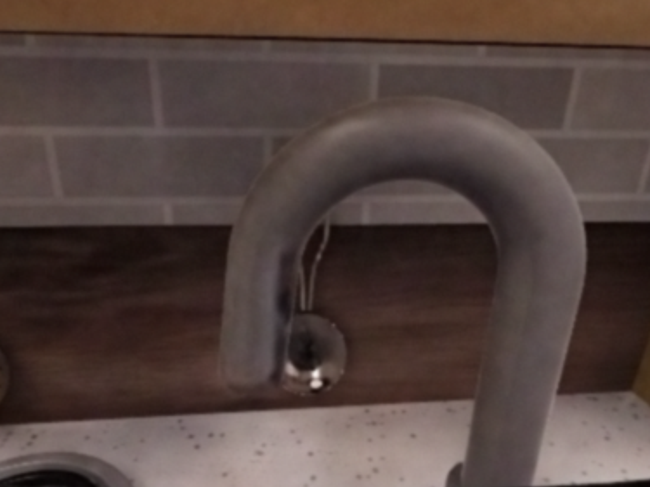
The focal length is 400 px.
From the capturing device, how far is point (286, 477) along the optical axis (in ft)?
0.736

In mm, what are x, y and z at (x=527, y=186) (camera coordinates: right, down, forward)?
(45, -13, 98)

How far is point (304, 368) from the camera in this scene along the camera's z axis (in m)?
0.253

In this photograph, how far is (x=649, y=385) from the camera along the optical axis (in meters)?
0.305

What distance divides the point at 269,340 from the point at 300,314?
0.140 m

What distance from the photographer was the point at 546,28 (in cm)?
19.2

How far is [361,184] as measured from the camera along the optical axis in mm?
100

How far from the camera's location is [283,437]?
0.828 feet

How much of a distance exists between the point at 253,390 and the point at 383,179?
69 mm

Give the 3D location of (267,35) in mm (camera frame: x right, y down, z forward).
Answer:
(-32, -104, 204)

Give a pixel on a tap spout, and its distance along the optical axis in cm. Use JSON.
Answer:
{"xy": [550, 233], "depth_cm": 10.2}

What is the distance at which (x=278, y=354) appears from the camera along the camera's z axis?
114 mm

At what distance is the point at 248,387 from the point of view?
0.371 ft
